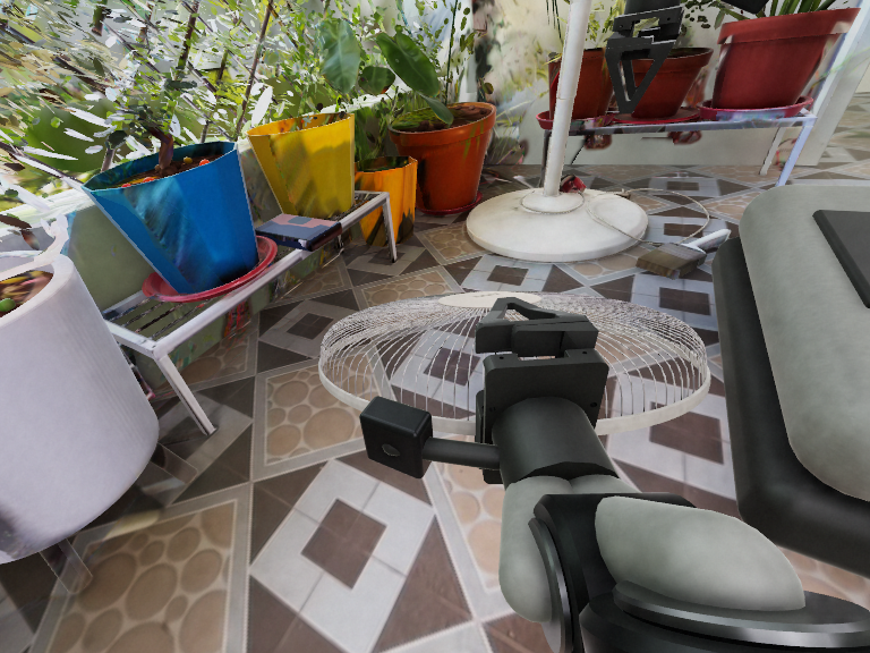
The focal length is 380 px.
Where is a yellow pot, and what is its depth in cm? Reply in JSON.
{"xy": [304, 162], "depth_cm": 65.9}
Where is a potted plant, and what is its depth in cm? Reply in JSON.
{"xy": [421, 77], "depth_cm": 72.1}
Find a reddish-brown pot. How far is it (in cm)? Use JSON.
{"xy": [793, 49], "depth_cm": 76.9}
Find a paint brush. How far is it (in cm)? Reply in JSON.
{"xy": [674, 265], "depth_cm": 70.1}
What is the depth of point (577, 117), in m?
1.009
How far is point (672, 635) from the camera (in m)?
0.075
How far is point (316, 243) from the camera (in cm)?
62.1
